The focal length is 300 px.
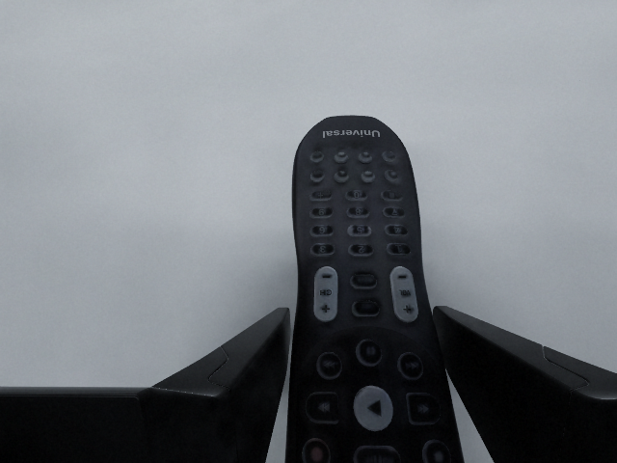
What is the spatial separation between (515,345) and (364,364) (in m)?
0.037

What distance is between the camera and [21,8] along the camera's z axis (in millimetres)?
395

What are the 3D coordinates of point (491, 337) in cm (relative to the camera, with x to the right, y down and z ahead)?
(4.5, 2.6, 7.3)

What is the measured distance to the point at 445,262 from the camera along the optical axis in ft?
0.511

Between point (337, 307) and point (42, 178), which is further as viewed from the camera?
point (42, 178)

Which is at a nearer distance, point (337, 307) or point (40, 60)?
point (337, 307)

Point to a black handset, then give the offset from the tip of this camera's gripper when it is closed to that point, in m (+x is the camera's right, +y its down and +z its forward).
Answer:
(367, 334), offset (0.001, -0.001, -0.016)

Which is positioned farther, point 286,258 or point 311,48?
point 311,48

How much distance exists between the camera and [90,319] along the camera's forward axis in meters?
0.152

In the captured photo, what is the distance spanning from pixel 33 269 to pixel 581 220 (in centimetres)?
31.1

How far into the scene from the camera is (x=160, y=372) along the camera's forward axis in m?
0.135

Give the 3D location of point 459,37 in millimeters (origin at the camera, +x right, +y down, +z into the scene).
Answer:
(143, -184, 280)

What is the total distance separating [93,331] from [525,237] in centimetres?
23.1

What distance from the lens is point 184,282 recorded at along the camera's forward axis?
0.160m

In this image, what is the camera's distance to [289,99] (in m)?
0.243

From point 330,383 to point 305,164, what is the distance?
0.080 metres

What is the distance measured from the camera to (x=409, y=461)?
0.076 m

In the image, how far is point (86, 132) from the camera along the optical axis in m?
0.237
